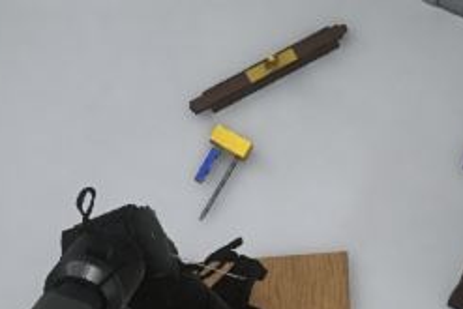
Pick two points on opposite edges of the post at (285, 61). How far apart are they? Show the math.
True size: about 16.3 cm
Edges: (191, 111), (348, 28)
Size in the image = sqrt((348 - 191)^2 + (111 - 28)^2) = 178 px
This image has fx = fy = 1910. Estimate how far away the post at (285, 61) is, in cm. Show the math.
Depth = focal length * true size / size in the image = 1910 * 16.3 / 178 = 174.9 cm
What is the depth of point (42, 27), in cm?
174.6
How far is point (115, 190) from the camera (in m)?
1.709
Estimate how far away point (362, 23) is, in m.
1.758
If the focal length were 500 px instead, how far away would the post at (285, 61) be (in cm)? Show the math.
Depth = focal length * true size / size in the image = 500 * 16.3 / 178 = 45.8 cm
